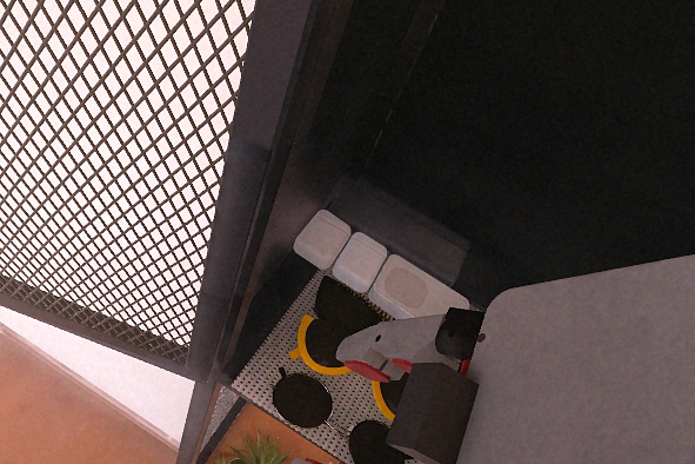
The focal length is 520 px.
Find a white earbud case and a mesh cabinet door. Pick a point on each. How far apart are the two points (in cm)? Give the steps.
White earbud case: at (318, 233), depth ≈ 53.4 cm
Mesh cabinet door: at (261, 91), depth ≈ 20.7 cm
Offset in the image plane ≈ 4.7 cm
Depth offset = 53.4 − 20.7 = 32.7 cm
Distance = √(offset in the image plane² + depth offset²) = √(4.7² + 32.7²) = 33.0 cm
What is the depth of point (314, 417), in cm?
41.1
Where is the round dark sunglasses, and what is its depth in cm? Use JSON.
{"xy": [309, 410], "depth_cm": 41.4}
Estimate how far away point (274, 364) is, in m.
0.448
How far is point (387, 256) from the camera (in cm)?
57.2
